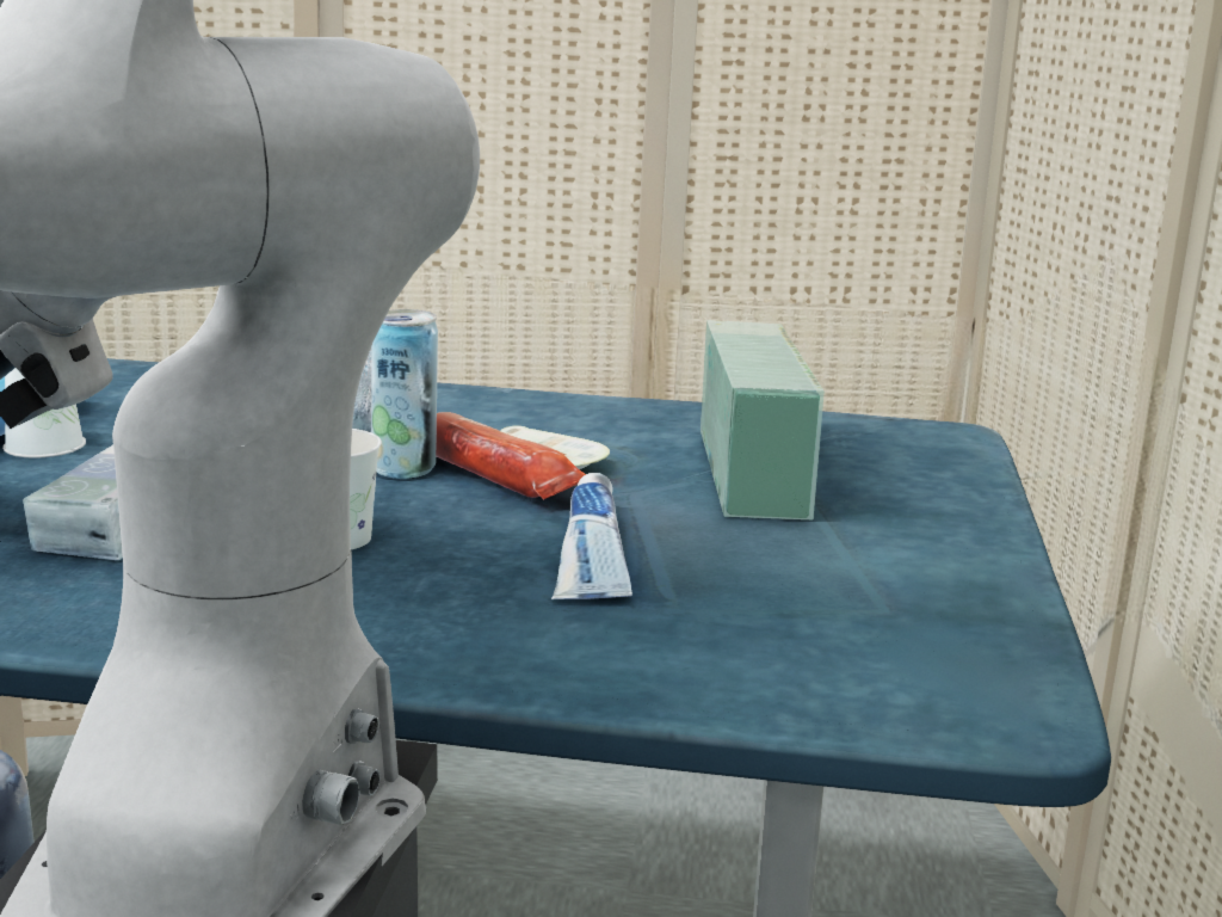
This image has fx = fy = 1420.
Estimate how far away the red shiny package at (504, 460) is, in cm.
130.9
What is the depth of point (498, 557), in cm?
111.2
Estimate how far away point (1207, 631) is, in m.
1.63
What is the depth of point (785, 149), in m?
2.05
